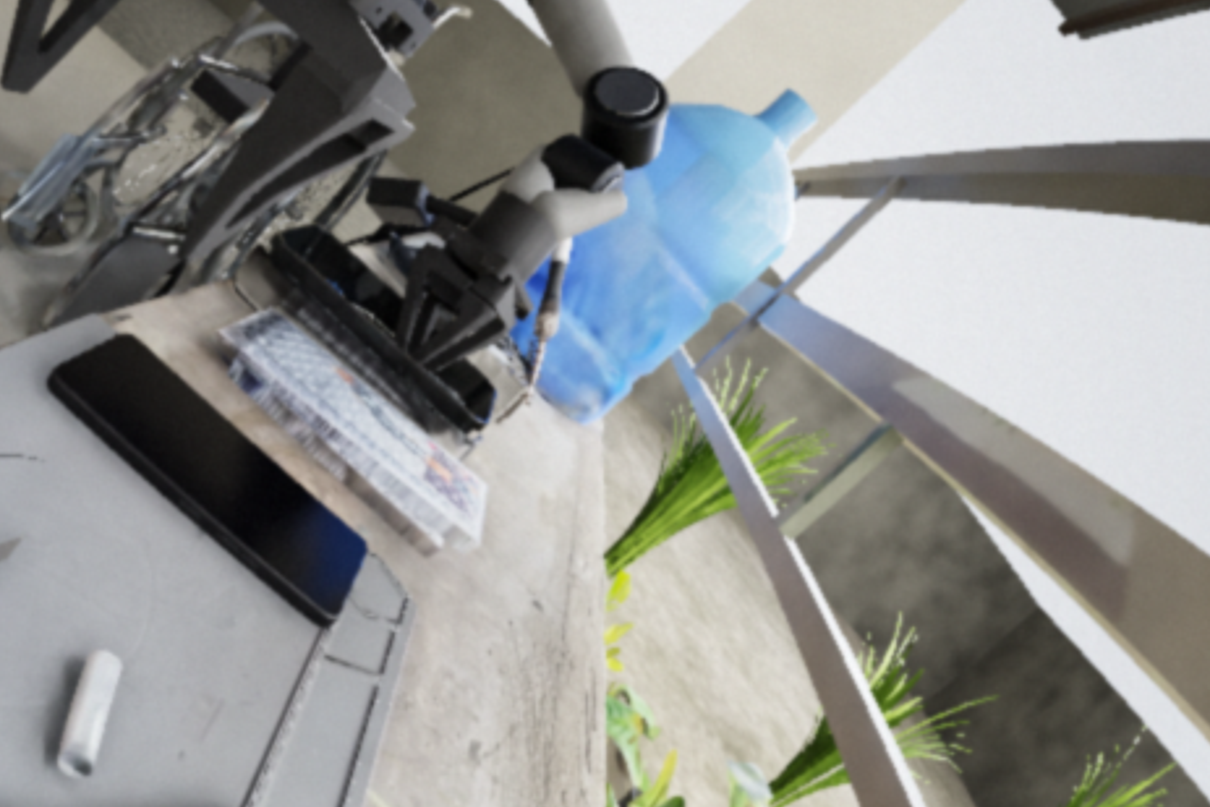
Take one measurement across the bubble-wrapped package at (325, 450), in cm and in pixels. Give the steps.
Actual span ≈ 15.6 cm
Opposite edges: (232, 366), (439, 552)
Apparent span = √((439 − 232)² + (552 − 366)²) = 278 px
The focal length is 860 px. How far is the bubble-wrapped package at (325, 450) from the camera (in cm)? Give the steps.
Depth = focal length × actual span / apparent span = 860 × 15.6 / 278 = 48.3 cm
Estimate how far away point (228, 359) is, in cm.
47.6
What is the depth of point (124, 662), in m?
0.26
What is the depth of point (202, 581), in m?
0.32
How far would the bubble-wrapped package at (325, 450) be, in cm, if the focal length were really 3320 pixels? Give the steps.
Depth = focal length × actual span / apparent span = 3320 × 15.6 / 278 = 186.3 cm
